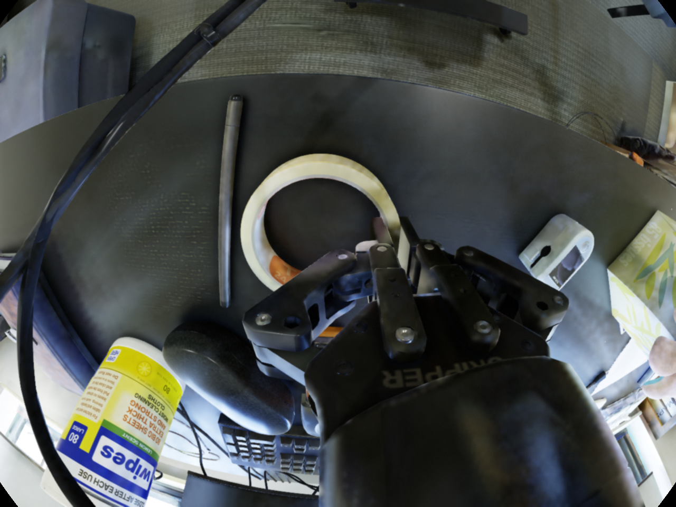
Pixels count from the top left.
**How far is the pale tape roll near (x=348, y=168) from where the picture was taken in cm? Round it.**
14 centimetres

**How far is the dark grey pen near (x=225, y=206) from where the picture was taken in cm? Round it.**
17 centimetres

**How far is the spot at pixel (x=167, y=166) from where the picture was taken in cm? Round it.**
16 centimetres

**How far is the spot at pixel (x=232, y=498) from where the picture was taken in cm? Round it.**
27 centimetres

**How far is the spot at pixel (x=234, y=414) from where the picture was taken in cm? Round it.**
24 centimetres

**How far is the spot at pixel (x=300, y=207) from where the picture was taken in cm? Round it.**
18 centimetres

